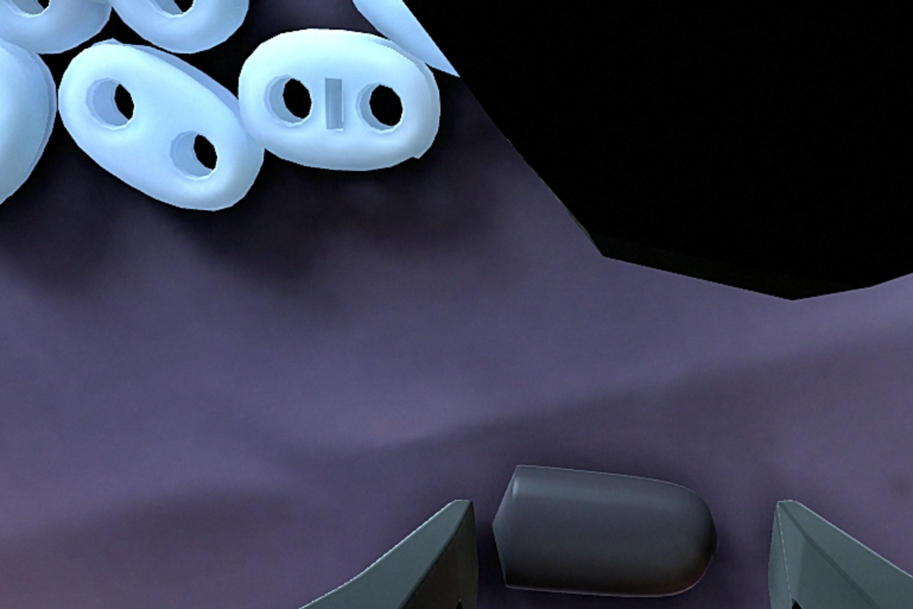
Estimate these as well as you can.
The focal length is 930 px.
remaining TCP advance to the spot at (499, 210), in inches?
0.3in
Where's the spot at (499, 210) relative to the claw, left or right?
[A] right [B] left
B
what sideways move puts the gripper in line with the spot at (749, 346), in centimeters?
right: 1.6cm
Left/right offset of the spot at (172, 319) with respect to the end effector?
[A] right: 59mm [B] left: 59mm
B
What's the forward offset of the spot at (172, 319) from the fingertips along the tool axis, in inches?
0.2in
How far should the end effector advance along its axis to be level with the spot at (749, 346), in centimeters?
0.6cm
